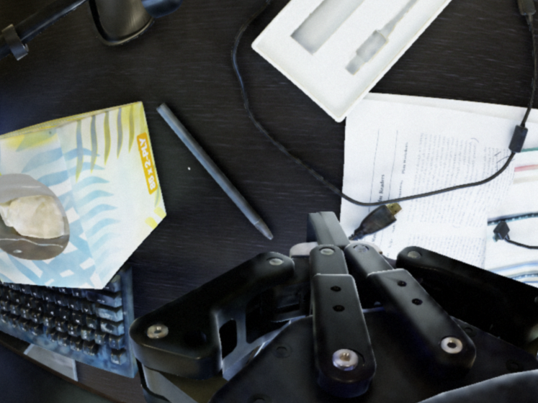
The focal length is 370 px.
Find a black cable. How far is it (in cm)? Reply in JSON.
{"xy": [518, 129], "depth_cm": 26.3}
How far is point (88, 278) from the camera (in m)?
0.226
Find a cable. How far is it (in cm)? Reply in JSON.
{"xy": [380, 220], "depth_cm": 30.5}
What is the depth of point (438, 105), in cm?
28.2
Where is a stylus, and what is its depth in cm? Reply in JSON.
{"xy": [223, 183], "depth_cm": 32.1}
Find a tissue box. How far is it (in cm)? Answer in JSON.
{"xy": [97, 178], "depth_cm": 23.7}
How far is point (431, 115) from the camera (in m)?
0.284
